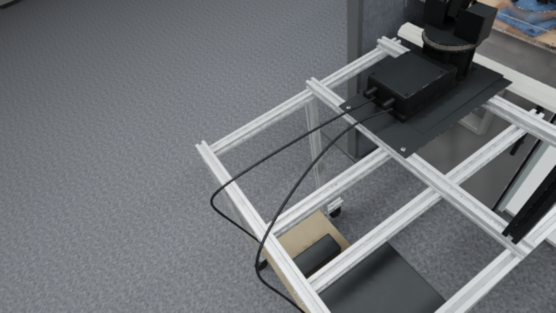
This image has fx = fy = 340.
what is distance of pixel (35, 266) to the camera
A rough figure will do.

about 1.22 metres

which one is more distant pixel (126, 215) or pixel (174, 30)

pixel (174, 30)

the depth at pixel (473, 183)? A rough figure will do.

about 1.04 metres

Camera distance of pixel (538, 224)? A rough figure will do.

about 0.45 metres

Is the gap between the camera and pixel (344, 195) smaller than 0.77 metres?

nope

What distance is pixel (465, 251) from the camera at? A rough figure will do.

about 1.01 metres

